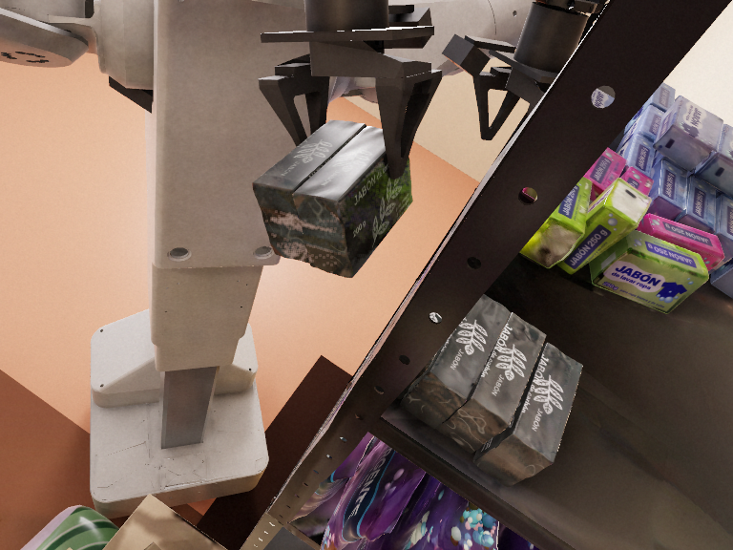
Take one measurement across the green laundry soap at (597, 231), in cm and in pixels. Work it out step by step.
Real size ≈ 11.5 cm
Edges: (561, 268), (639, 190)
Size in the image = sqrt((639 - 561)^2 + (268 - 190)^2) = 110 px
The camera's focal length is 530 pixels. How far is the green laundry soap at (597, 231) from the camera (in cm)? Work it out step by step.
Distance from the camera = focal length * real size / size in the image = 530 * 11.5 / 110 = 55.4 cm
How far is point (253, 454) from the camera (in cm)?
165.7
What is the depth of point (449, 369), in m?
0.393
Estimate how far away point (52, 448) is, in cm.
172.0
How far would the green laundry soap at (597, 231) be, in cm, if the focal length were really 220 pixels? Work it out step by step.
Distance from the camera = focal length * real size / size in the image = 220 * 11.5 / 110 = 23.0 cm
